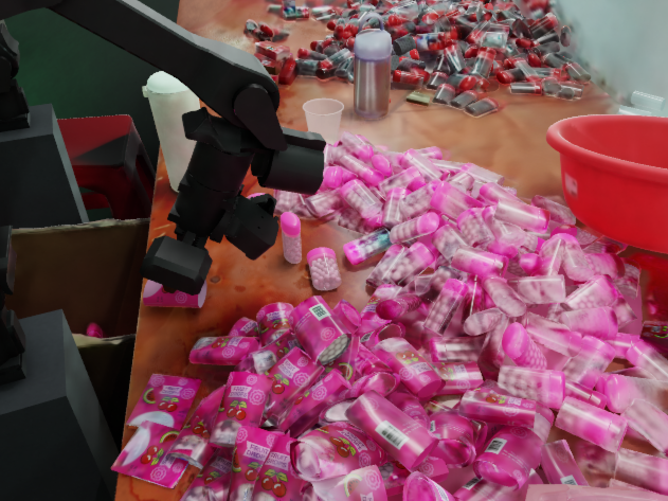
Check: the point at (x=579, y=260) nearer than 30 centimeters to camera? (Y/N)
N
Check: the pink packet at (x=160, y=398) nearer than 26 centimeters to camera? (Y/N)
N
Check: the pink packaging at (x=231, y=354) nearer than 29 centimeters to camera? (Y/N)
N
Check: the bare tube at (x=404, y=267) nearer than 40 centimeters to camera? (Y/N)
N
